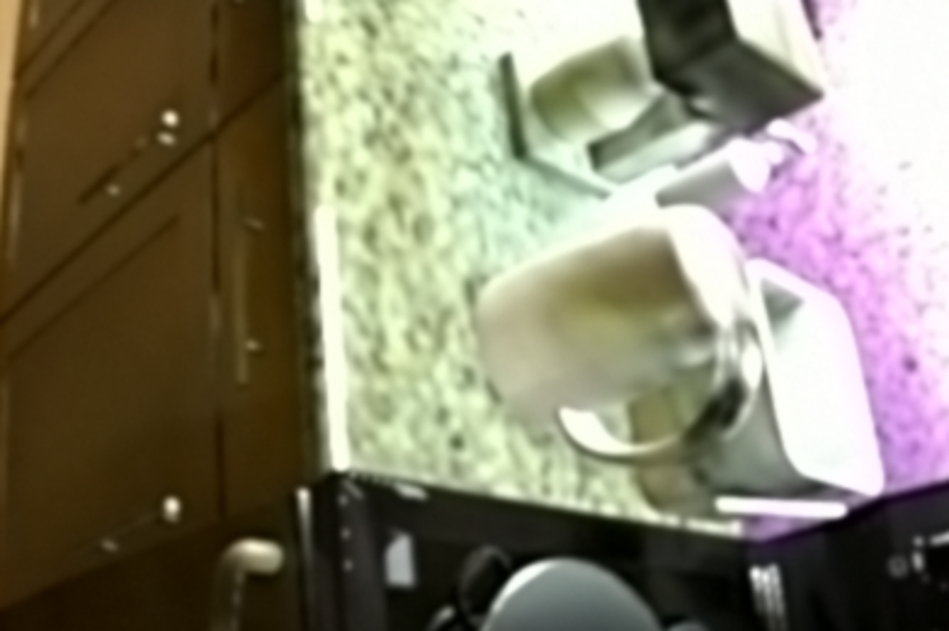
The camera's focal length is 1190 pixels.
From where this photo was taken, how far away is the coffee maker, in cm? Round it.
107 cm from the camera.
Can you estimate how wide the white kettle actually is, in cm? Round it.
24 cm or so.
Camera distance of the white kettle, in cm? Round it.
About 101 cm.
